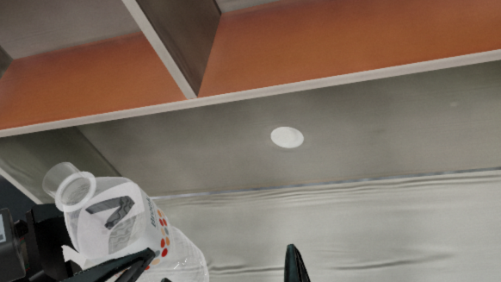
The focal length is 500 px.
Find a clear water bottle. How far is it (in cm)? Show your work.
Pixel: (126, 227)
Opposite edges: (94, 262), (155, 203)
Apparent size = sqrt((155 - 94)^2 + (262 - 203)^2) = 85 px
Physical size ≈ 7.1 cm
Distance = focal length * physical size / apparent size = 500 * 7.1 / 85 = 41.8 cm
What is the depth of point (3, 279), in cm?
36.0
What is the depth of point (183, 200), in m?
0.863
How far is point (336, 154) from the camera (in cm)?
73.2
